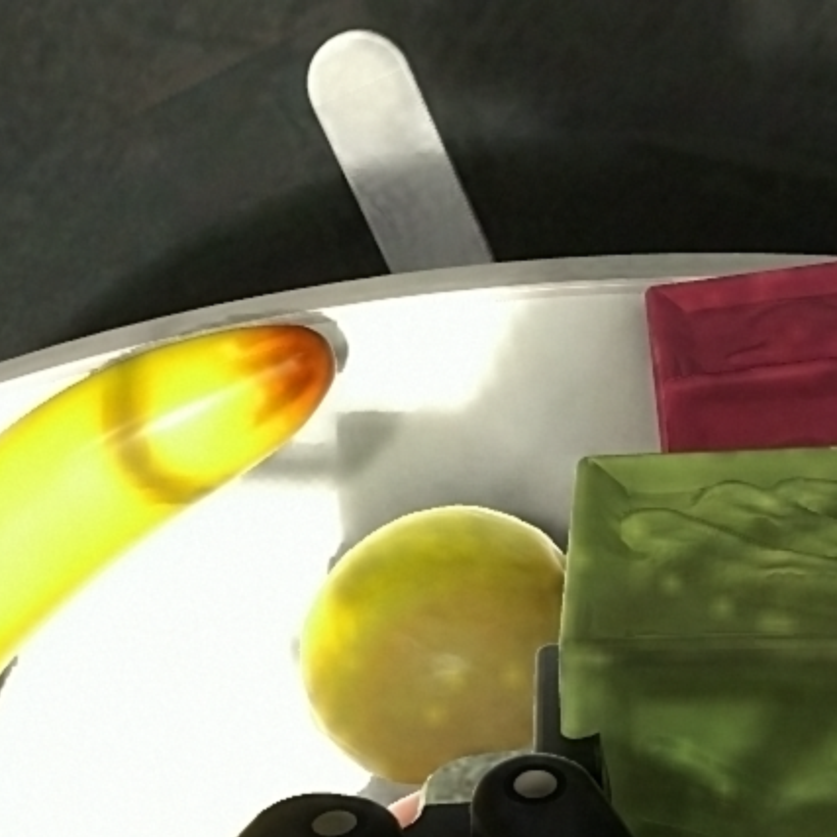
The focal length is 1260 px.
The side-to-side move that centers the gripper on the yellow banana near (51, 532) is 120 mm left.
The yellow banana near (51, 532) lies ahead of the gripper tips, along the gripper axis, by 68 mm.
